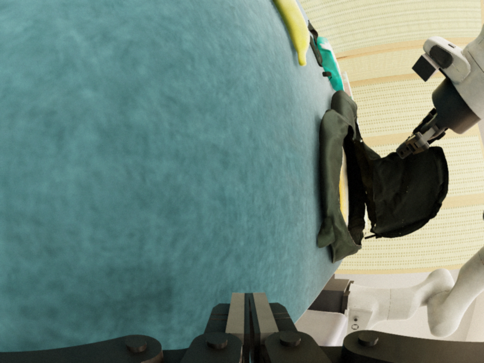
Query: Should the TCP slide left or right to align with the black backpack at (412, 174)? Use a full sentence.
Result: The side of the gripper that the black backpack at (412, 174) is on is the right.
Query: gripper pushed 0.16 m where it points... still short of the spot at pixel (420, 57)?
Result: No.
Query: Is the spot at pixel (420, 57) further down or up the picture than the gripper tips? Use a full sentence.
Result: In the picture, the spot at pixel (420, 57) appears further up.
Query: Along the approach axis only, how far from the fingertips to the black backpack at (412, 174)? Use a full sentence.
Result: The along-axis distance from the fingertips to the black backpack at (412, 174) works out to 23.0 cm.
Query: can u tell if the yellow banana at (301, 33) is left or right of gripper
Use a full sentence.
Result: In this image, the yellow banana at (301, 33) sits on the gripper's right.
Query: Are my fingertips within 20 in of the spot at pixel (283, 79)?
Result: Yes.
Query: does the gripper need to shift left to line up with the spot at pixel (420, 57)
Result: No.
